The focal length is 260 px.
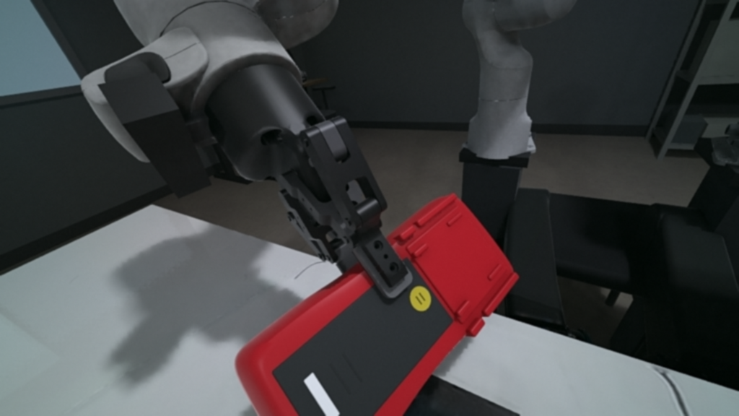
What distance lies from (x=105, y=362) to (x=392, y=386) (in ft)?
1.01

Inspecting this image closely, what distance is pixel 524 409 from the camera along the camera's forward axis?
0.19m

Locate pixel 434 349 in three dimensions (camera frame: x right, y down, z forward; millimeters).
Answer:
(39, 87, 161)

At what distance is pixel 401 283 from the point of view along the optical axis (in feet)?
0.54

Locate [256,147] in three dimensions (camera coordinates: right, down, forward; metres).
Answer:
(-0.071, -0.038, 0.167)

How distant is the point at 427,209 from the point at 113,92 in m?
0.19

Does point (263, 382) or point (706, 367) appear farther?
point (706, 367)

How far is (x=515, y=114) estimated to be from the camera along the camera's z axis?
636 mm

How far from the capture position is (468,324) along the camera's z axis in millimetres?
175

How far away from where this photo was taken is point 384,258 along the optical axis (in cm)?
15.7

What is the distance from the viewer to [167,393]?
0.23 m

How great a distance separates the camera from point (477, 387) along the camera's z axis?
0.20 meters

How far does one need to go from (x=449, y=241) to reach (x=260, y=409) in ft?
0.49

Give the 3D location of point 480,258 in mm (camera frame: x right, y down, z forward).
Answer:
(82, 37, 196)

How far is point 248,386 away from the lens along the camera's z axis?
133 mm

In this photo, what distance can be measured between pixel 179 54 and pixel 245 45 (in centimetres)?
3.8

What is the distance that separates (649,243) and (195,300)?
35.71 inches

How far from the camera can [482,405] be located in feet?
0.64

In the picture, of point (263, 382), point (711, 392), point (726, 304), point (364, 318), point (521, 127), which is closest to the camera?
point (263, 382)

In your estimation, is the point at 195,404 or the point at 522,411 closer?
the point at 522,411

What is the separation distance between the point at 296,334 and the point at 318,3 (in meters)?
0.26

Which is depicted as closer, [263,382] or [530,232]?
[263,382]

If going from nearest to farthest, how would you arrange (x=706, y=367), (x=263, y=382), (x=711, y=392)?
(x=263, y=382) < (x=711, y=392) < (x=706, y=367)
